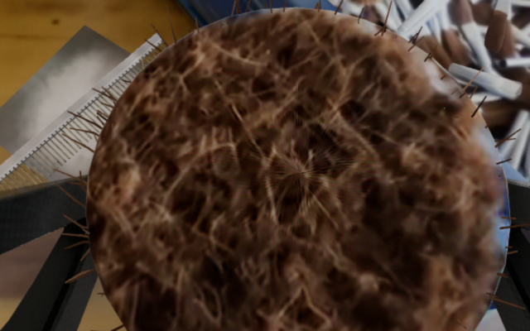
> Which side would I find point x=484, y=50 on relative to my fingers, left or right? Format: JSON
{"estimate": "right"}
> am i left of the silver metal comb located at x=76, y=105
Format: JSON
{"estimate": false}
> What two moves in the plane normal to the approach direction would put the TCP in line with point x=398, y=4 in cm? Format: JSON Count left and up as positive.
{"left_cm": -5.9, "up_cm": 3.8}
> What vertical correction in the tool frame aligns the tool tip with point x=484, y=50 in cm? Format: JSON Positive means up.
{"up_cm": 1.6}
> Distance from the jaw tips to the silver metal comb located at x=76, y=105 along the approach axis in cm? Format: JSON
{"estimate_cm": 16.6}
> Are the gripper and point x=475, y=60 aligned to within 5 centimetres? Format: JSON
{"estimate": false}
